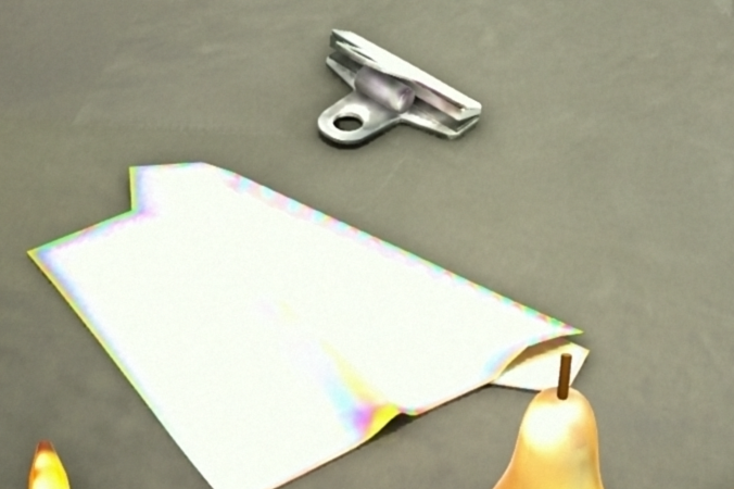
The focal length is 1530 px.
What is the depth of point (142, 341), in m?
0.645
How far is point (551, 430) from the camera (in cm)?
52.2
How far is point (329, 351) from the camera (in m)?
0.646
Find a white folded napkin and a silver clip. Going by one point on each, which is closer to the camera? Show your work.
White folded napkin: pixel (186, 314), depth ≈ 65.8 cm
Silver clip: pixel (394, 86), depth ≈ 75.8 cm
Comparison: 65.8 < 75.8
Answer: white folded napkin
